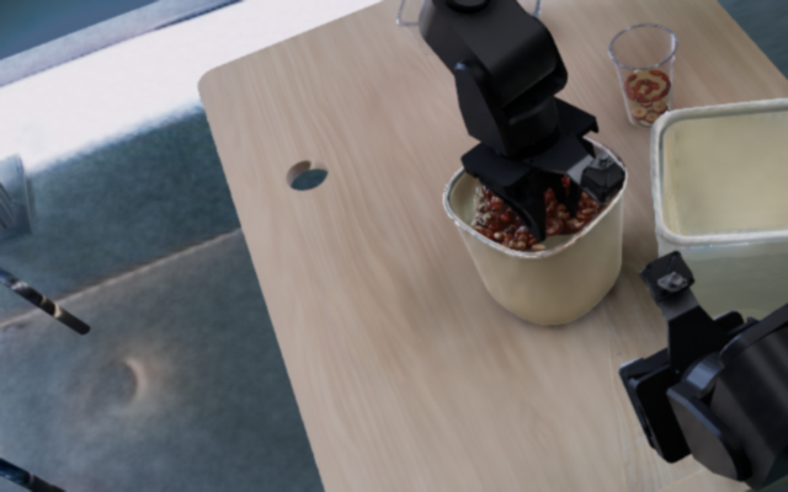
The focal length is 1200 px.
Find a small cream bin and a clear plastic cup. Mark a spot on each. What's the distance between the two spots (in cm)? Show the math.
Small cream bin: at (554, 299), depth ≈ 109.8 cm
Clear plastic cup: at (638, 78), depth ≈ 121.0 cm
Difference across the image ≈ 24.0 cm
Depth difference = 121.0 - 109.8 = 11.2 cm
Total distance = √(difference across the image² + depth difference²) = √(24.0² + 11.2²) = 26.5 cm
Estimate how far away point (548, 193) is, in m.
1.068
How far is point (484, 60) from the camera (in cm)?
91.3
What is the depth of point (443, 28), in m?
0.931
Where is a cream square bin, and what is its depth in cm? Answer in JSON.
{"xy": [754, 242], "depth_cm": 97.1}
